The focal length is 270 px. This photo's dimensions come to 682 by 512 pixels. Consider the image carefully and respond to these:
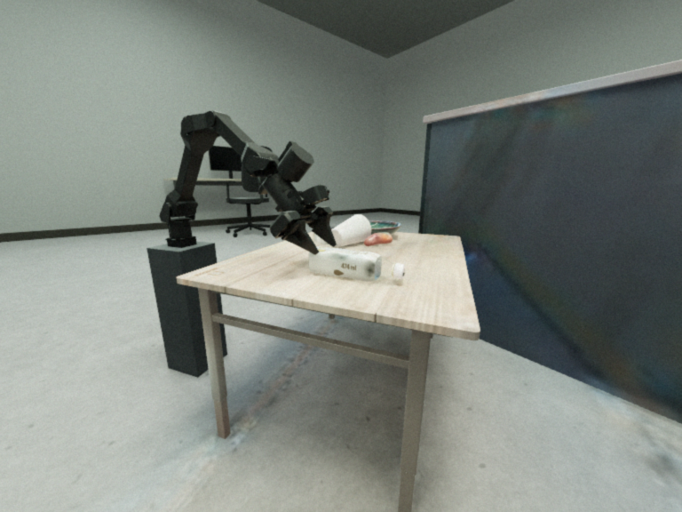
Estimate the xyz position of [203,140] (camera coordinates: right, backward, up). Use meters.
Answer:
(-0.373, -0.731, 0.312)

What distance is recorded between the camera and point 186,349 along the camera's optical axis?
91.1 cm

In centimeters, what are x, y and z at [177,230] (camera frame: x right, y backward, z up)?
(-52.3, -85.9, 8.1)

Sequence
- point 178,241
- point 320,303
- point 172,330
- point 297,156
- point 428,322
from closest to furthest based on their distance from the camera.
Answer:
point 428,322 < point 320,303 < point 297,156 < point 178,241 < point 172,330

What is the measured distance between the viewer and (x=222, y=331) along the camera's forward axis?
1.014 metres

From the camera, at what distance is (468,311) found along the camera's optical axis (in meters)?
0.430

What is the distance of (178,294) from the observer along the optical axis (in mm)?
858

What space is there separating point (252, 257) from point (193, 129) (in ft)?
1.161

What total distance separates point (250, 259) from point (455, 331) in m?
0.545

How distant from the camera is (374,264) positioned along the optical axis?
54.2 cm

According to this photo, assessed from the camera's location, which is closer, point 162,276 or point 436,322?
point 436,322

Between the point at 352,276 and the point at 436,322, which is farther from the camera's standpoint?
the point at 352,276

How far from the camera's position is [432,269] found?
0.646 m

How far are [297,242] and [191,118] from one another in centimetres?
43.5

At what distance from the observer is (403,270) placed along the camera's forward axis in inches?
21.36

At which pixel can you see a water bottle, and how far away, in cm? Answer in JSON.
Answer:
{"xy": [347, 260], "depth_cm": 56.3}

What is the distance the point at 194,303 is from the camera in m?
0.884

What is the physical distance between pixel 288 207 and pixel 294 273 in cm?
14.8
